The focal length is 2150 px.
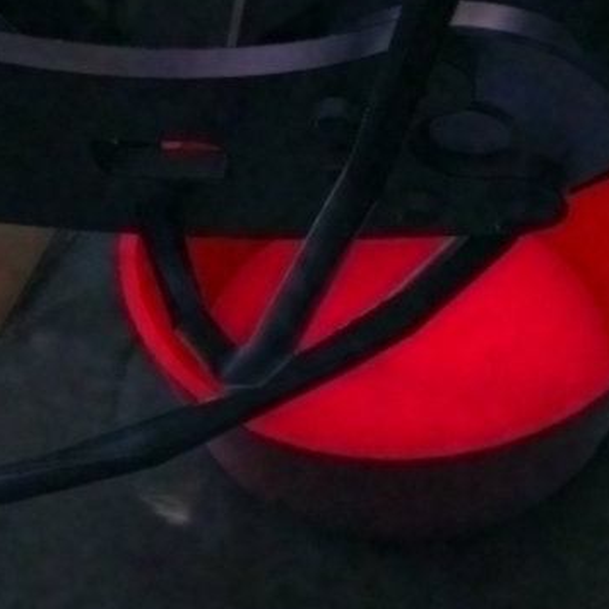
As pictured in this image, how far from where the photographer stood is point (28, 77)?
177mm

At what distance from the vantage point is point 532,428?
39.3 centimetres

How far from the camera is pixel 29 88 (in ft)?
0.587

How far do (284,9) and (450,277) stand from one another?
3.5 cm

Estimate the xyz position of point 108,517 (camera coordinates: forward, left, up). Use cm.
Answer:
(43.5, 4.0, -4.3)

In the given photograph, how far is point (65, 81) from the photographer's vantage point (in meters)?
0.177

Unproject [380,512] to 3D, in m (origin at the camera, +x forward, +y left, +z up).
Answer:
(0.414, -0.015, -0.040)

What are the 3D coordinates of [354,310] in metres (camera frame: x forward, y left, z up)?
(0.462, -0.011, -0.001)

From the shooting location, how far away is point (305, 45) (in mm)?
171

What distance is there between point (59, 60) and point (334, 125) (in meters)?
0.023

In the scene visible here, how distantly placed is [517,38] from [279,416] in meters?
0.282

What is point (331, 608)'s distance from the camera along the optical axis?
0.418 metres

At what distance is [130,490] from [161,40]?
0.249 meters

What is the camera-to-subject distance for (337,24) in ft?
0.568

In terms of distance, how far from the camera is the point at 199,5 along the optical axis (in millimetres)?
206

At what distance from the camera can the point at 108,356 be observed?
0.464 meters
